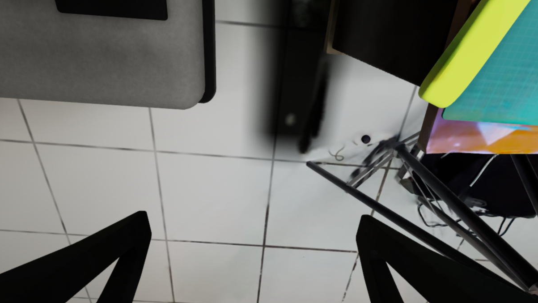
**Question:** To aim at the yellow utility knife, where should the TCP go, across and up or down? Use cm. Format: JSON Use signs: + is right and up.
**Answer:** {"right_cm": 15.0, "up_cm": 8.0}

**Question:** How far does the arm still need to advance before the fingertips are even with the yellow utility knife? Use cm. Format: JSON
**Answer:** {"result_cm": 10.6}

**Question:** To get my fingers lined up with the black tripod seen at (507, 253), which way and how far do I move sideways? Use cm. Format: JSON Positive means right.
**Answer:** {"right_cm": 31.1}

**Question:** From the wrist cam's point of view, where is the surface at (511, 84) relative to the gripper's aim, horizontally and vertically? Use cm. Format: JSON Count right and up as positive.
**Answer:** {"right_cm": 18.9, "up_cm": 3.1}

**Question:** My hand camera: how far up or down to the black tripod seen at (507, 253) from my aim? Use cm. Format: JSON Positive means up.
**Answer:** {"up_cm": -18.5}

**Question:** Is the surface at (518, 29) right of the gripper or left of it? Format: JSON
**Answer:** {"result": "right"}

